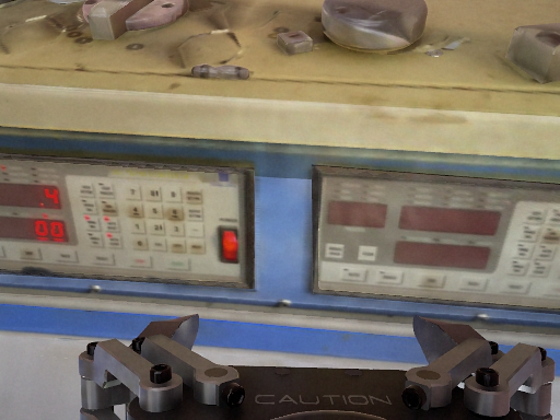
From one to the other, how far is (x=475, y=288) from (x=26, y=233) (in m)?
0.325

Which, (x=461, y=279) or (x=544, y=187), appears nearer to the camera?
(x=544, y=187)

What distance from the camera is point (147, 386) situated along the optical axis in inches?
4.47

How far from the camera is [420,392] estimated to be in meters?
0.114

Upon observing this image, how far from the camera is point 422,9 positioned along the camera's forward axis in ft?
1.073

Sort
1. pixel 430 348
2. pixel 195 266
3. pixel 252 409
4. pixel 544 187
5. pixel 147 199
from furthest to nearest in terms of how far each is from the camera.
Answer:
pixel 195 266, pixel 147 199, pixel 544 187, pixel 430 348, pixel 252 409

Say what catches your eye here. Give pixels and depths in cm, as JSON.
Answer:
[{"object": "machine control panel", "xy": [500, 265], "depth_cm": 33.5}, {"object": "metal block", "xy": [302, 41], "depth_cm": 32.7}]

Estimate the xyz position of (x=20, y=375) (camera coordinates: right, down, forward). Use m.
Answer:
(-0.158, 0.101, 0.300)

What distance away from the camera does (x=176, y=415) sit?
0.112m

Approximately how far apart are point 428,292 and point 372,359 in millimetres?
83

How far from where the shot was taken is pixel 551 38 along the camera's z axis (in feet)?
0.970

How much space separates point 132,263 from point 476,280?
0.246 m

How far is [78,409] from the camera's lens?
0.292 metres

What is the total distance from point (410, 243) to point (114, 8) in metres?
0.258

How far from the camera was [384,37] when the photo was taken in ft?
1.049

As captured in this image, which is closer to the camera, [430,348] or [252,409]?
[252,409]

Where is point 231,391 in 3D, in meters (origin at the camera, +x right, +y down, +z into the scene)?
(-0.011, 0.042, 0.114)

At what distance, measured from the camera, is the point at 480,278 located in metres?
0.342
